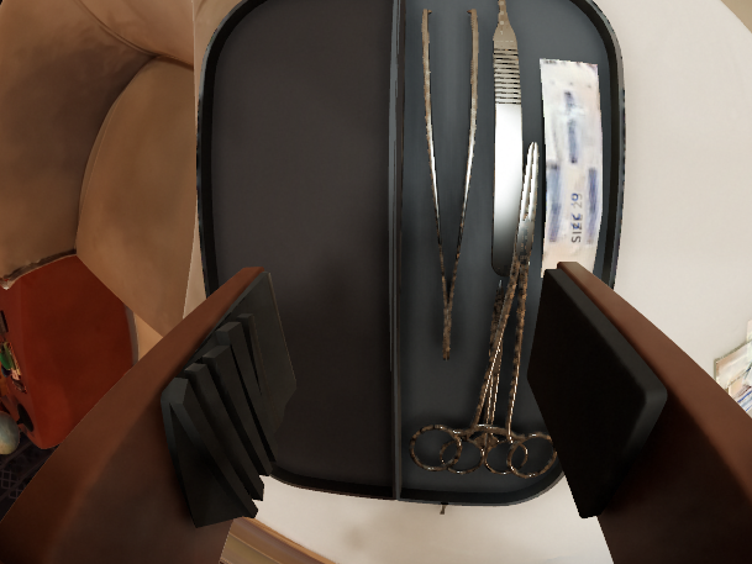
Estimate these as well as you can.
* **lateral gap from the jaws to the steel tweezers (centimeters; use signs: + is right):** +2.0
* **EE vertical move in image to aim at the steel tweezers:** up
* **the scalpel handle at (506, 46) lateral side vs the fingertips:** right
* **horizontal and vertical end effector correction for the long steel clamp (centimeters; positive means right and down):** +4.7, -2.1
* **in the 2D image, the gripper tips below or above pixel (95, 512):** above
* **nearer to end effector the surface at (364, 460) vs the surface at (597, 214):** surface at (597, 214)
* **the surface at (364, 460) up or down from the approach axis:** down
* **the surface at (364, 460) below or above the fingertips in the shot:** below
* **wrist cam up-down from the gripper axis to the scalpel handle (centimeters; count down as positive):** -7.4
